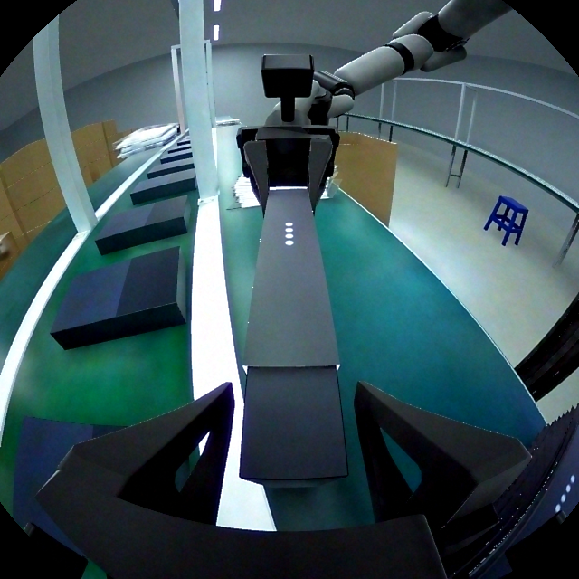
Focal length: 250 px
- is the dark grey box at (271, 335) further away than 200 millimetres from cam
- No.
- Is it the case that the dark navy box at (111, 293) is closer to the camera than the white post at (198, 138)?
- Yes.
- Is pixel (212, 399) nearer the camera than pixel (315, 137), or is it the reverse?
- Pixel (212, 399).
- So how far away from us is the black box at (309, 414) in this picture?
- Approx. 73 millimetres.
